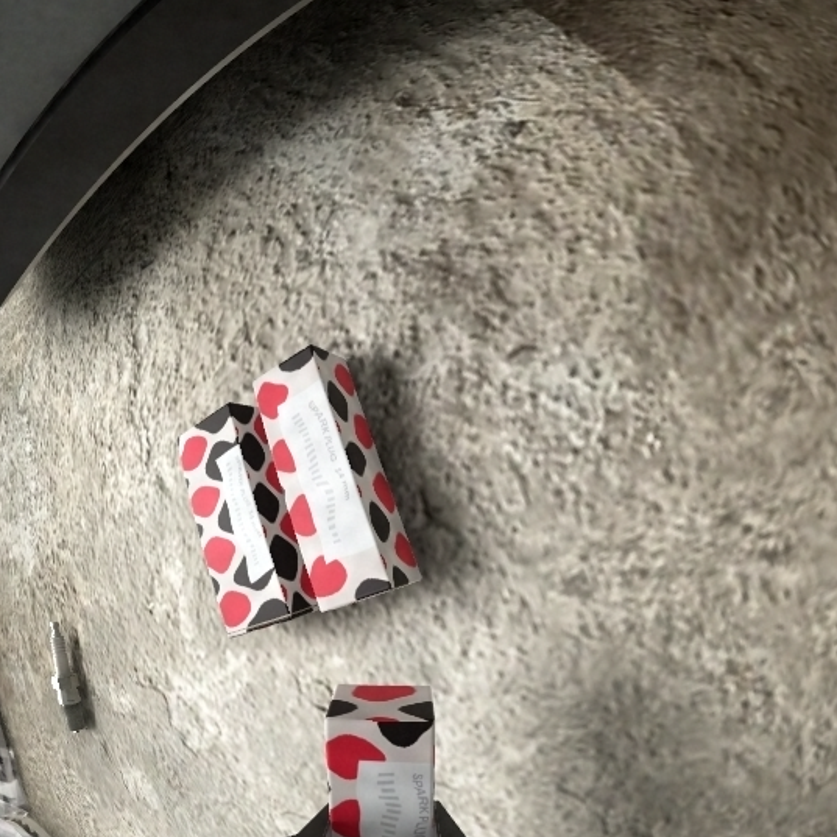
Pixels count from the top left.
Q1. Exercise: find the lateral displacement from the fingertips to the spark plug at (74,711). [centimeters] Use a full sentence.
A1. Lining my fingers up with the spark plug at (74,711) takes a sideways move of 20.8 cm to the left.

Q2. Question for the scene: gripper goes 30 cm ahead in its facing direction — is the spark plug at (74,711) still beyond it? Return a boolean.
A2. false

